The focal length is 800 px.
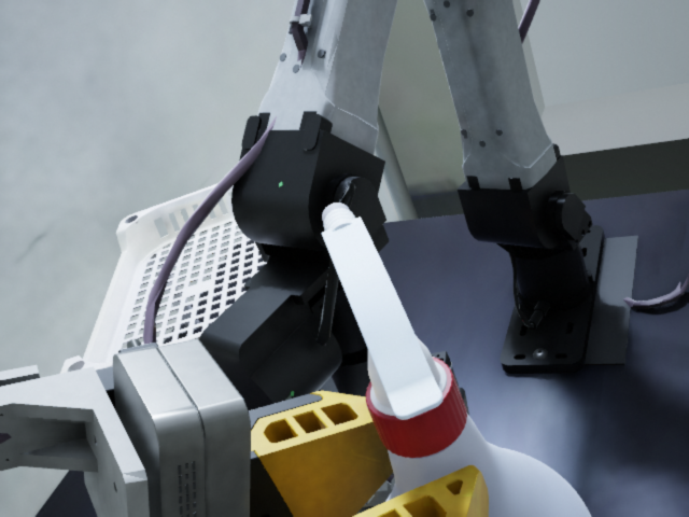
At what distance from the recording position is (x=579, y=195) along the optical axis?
2.21 meters

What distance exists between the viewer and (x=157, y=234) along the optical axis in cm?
85.9

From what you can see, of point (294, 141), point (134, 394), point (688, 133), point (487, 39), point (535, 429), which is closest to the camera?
point (134, 394)

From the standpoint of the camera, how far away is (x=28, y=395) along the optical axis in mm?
207

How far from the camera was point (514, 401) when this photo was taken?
65.8 cm

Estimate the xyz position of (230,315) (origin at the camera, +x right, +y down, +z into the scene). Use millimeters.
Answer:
(-66, 33, 464)

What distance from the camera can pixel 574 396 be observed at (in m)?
0.64

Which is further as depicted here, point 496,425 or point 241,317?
point 496,425

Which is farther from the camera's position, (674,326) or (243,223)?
(674,326)

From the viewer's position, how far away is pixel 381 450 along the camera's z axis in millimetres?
286

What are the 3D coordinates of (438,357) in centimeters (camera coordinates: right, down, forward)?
(6.6, 6.9, 56.4)

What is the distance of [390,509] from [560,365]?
0.45 metres

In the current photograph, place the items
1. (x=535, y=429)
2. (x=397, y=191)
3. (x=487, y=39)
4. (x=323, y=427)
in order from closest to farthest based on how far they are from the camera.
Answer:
(x=323, y=427), (x=487, y=39), (x=535, y=429), (x=397, y=191)

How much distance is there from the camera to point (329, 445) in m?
0.27

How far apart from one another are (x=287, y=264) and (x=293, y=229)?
0.130ft

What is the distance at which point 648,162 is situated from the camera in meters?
2.23

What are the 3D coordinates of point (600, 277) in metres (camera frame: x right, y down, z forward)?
(0.239, 0.018, 0.747)

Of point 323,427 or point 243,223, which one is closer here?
point 323,427

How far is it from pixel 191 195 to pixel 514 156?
375mm

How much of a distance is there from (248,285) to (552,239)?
0.953ft

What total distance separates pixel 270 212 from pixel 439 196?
204.8cm

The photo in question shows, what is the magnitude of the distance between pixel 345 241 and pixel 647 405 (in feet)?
1.42

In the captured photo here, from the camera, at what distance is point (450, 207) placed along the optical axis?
7.875 ft
